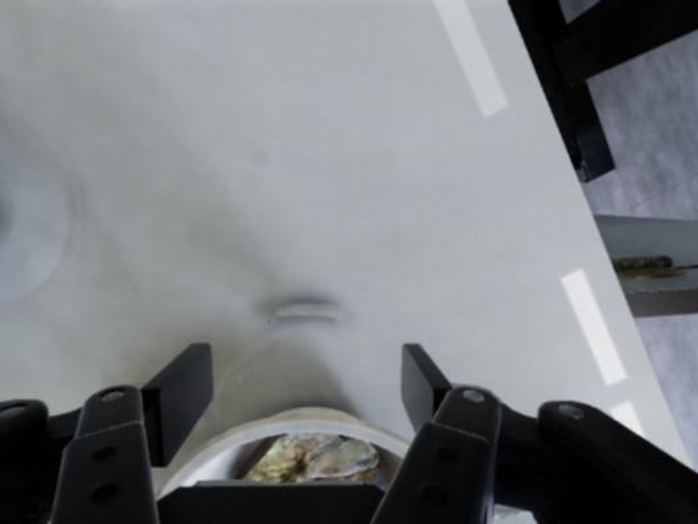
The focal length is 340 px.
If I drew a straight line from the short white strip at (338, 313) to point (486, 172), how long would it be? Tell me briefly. My estimate is 0.108 m.
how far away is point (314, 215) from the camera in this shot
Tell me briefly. That's 0.181 m.
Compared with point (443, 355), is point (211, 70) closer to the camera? Yes.
